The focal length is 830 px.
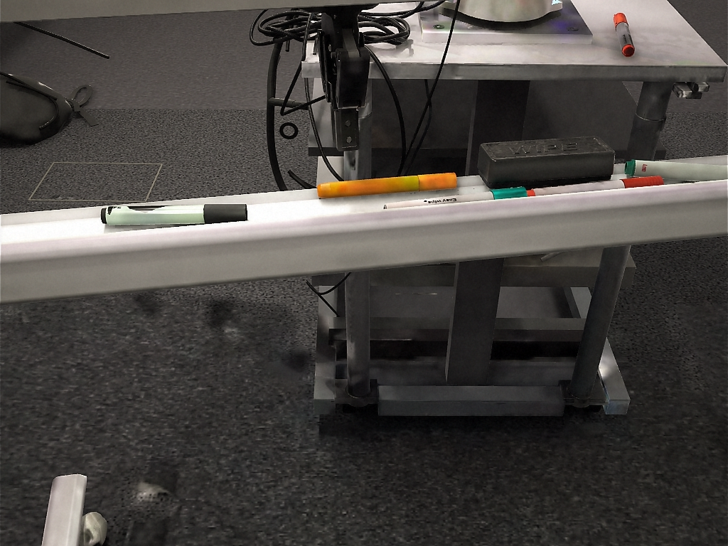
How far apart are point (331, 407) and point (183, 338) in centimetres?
44.1

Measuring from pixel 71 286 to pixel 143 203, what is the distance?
0.115m

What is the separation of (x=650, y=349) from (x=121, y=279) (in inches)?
54.27

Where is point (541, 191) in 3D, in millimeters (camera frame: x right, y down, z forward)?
(171, -78, 801)

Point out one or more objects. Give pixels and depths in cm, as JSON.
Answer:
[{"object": "black whiteboard eraser", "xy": [568, 162], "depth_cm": 80.7}, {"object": "marker", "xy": [111, 215], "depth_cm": 76.8}, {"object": "orange cylinder", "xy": [405, 182], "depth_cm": 82.0}]

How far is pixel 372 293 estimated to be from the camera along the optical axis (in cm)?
187.6

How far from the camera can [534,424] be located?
163.0 cm

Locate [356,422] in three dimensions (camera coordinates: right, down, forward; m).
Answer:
(-0.015, 0.293, 1.629)

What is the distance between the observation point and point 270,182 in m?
2.389

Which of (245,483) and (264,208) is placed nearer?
(264,208)

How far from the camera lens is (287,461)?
5.081ft

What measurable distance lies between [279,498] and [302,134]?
143.1cm

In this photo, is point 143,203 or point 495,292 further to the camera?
point 495,292

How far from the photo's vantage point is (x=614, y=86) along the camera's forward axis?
5.140 ft

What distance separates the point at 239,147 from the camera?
8.405 ft

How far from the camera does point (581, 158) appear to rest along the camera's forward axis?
0.807m

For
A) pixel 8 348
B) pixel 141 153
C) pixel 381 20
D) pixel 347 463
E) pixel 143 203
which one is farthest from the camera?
pixel 141 153

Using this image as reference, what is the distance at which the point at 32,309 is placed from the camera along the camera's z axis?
1907 mm
